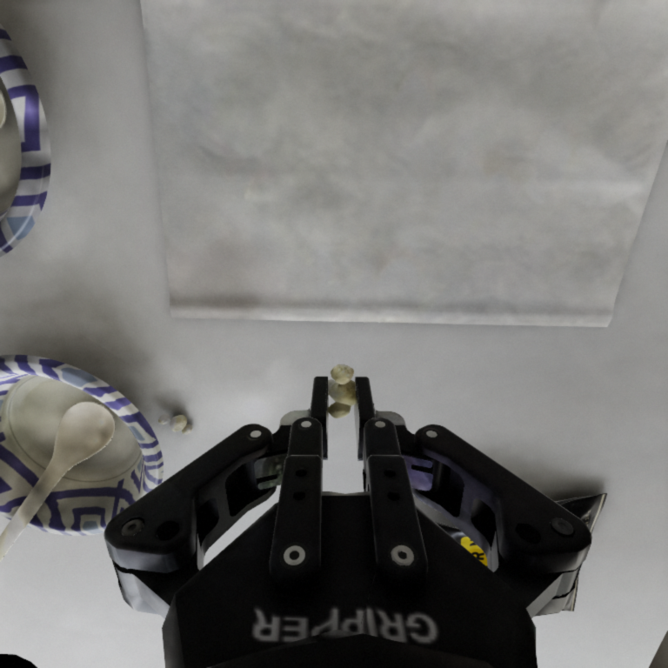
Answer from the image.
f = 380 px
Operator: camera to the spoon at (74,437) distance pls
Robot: 28.0 centimetres
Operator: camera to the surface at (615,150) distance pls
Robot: 21.4 centimetres
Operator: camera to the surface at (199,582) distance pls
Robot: 9.0 centimetres
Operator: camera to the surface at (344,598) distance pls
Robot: 8.6 centimetres
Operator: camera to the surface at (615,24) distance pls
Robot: 19.1 centimetres
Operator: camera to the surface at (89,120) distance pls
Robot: 20.9 centimetres
